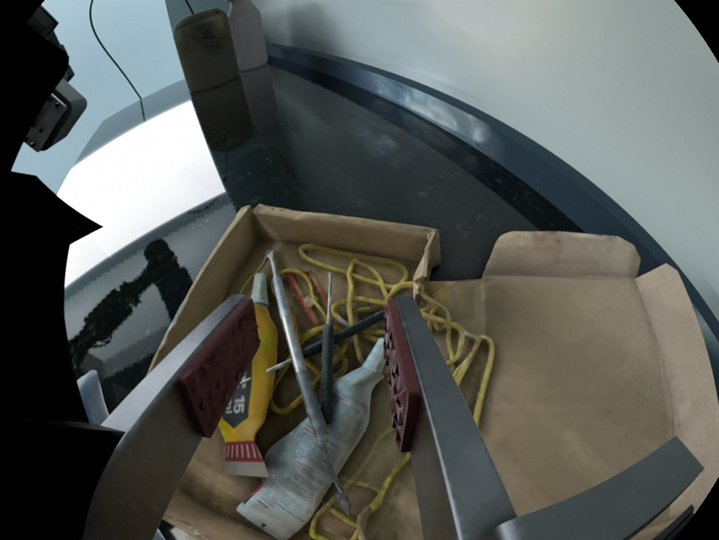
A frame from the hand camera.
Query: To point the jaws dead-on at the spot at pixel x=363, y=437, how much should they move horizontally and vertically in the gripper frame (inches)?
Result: 0.5 inches right / 2.6 inches down
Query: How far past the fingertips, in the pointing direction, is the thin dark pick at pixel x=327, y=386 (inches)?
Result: about 0.7 inches
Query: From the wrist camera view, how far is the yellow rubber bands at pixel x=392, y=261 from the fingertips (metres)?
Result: about 0.097 metres
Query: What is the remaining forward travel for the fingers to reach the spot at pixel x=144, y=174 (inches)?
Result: about 9.0 inches
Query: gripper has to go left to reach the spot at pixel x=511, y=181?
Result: nope
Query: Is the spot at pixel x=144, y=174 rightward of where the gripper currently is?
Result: nope
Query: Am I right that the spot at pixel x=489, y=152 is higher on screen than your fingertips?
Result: yep
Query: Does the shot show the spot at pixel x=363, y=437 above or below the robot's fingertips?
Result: below
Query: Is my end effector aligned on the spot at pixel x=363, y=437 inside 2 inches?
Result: nope
